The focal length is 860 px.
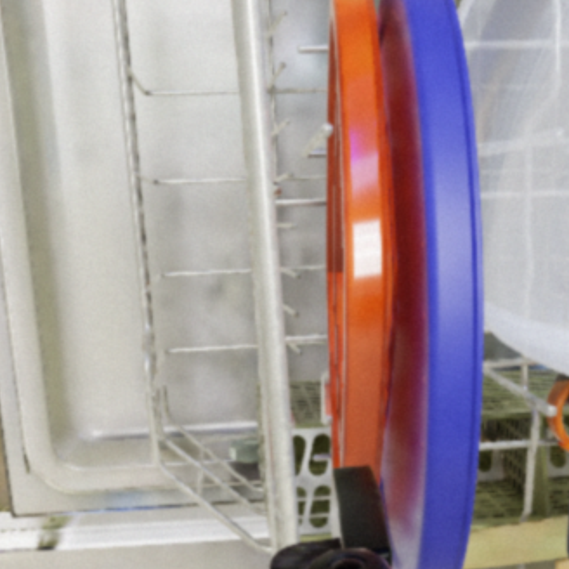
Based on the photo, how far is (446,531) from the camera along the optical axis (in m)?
0.202

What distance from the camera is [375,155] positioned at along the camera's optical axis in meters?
0.221

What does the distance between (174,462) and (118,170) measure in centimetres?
23.7

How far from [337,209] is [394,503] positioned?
0.128 meters

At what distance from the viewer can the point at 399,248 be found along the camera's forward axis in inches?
10.06

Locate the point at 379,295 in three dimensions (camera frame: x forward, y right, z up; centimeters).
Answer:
(21.1, 2.3, -0.3)

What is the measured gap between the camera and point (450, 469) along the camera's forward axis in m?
0.193

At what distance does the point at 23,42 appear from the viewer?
0.687m

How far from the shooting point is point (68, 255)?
717 mm

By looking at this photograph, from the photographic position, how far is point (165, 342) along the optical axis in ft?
2.386

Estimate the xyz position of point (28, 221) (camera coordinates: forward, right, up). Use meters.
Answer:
(0.684, -0.195, 0.045)

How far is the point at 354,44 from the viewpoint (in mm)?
245

